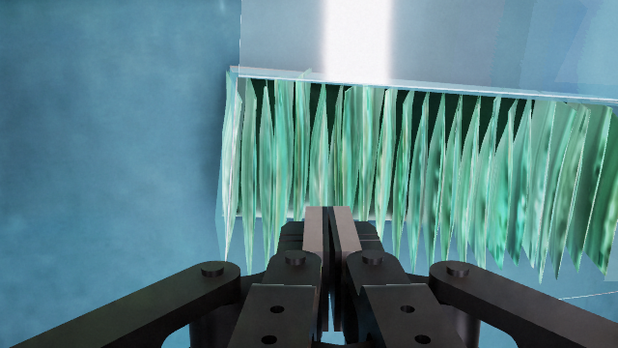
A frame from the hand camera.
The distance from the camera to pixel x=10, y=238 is 305 mm.
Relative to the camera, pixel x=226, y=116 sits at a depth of 270 mm.
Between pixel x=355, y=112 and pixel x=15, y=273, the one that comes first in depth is pixel x=355, y=112.
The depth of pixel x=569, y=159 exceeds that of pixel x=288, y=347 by 203 mm.
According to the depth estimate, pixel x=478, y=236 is 287 mm from the camera.
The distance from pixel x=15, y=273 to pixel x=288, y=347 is 291 mm.
